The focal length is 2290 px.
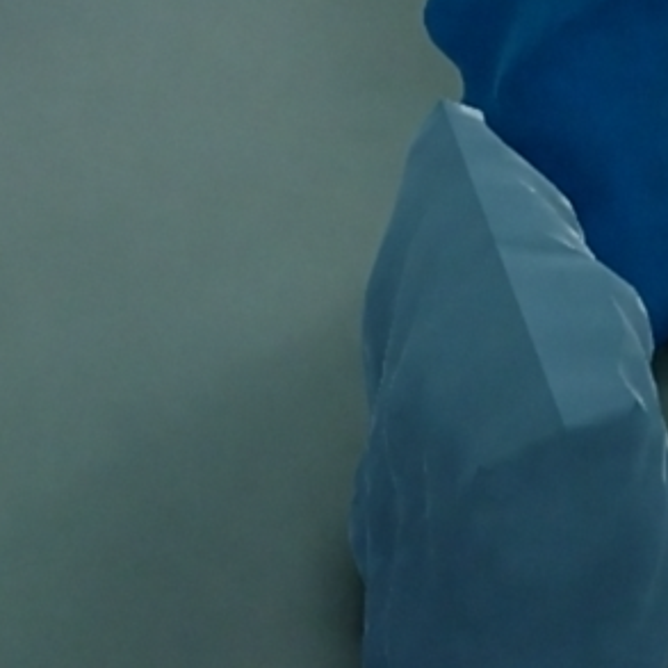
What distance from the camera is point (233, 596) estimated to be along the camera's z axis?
13.27 inches

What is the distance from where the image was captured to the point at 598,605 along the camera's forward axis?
0.961 feet

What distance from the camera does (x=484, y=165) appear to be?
12.14 inches

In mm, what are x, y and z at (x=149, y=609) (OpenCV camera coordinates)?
(-27, 40, 336)

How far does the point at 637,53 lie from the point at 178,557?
100mm

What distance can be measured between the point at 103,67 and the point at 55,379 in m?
0.096

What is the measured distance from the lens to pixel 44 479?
0.360 m

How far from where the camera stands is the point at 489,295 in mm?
292

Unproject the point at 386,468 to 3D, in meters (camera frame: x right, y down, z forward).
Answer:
(0.007, 0.018, 0.309)

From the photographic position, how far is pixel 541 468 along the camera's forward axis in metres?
0.276

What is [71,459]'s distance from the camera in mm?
363

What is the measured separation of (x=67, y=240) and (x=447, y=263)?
0.126 metres

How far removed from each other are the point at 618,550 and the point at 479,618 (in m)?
0.020

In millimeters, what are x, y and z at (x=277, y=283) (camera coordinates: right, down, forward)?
(-10, -9, 394)

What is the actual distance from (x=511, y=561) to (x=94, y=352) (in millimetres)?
118

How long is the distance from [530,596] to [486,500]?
0.017m

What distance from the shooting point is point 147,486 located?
1.170 feet

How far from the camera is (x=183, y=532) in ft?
1.142
